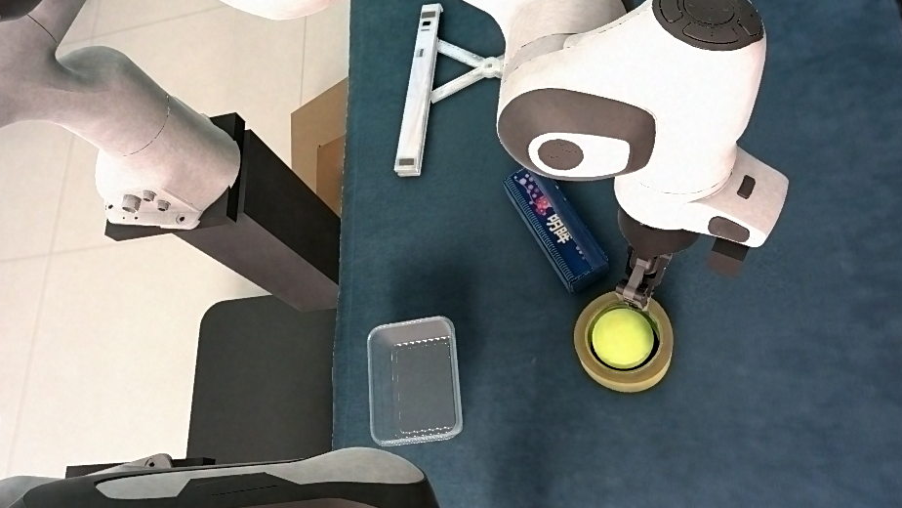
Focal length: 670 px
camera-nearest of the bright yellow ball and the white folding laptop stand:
The bright yellow ball
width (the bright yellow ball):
6.3 cm
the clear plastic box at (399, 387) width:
10.5 cm
